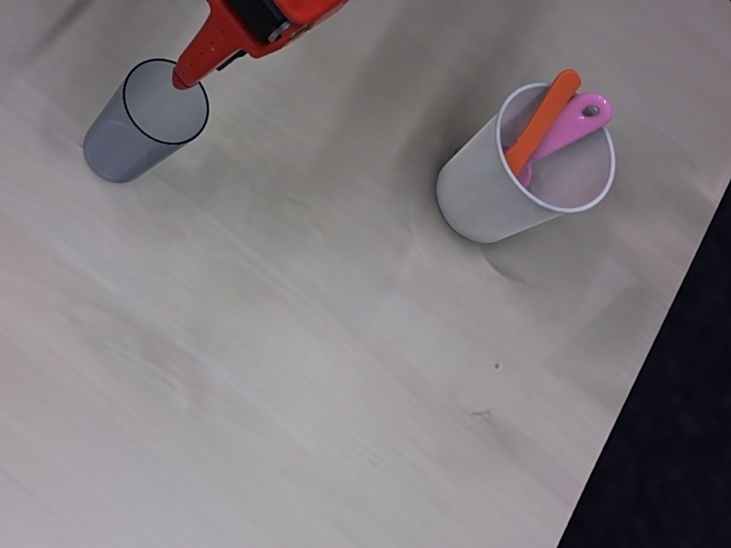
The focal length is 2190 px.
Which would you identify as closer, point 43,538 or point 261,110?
point 43,538

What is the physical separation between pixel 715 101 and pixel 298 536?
0.409 metres

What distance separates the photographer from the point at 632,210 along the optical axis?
1266 millimetres

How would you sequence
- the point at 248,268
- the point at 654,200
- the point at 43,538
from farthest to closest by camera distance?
the point at 654,200 → the point at 248,268 → the point at 43,538

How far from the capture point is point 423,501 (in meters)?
1.139

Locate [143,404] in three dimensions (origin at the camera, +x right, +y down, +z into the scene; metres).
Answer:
(-0.110, 0.064, 1.081)

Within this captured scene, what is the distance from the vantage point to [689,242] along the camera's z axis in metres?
1.279

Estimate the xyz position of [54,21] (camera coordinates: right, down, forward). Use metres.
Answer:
(-0.160, -0.130, 1.126)

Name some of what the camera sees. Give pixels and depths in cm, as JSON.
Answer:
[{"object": "transparent cup", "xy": [135, 110], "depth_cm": 111.2}, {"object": "orange knife", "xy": [550, 100], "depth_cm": 115.4}]

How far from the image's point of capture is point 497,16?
1265 millimetres

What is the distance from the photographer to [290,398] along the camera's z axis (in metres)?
1.121

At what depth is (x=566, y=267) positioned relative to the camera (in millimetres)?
1231

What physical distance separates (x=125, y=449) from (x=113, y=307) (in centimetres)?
7.3

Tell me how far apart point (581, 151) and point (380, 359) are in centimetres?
15.8

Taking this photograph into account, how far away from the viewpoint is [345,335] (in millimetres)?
1148

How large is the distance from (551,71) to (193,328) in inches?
11.54

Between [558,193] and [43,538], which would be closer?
[43,538]

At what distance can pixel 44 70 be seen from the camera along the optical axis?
3.656 ft
